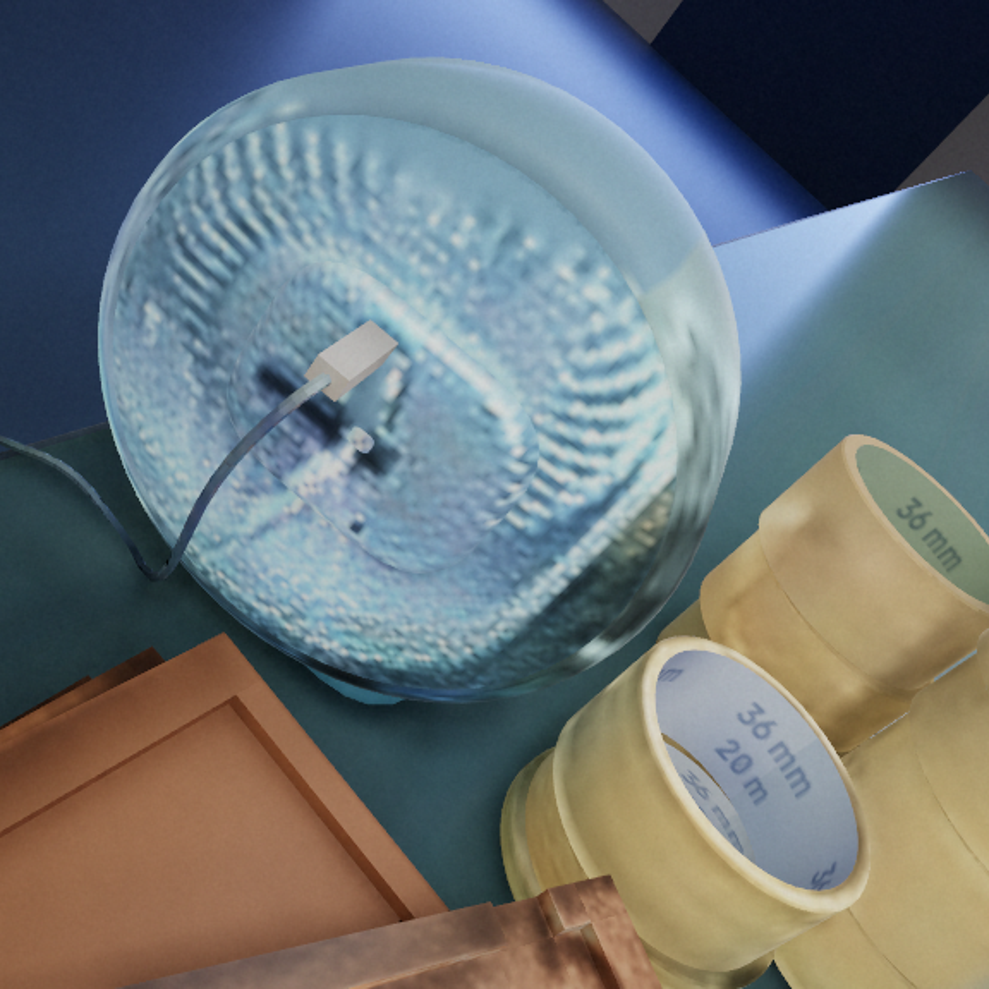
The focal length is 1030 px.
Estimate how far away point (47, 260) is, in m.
1.58
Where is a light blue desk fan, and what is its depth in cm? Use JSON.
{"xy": [478, 237], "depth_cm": 21.6}
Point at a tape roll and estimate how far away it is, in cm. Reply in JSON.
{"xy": [835, 524], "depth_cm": 35.0}
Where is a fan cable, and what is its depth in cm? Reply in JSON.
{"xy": [309, 392], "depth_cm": 20.0}
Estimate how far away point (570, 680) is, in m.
0.37
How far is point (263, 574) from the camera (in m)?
0.28
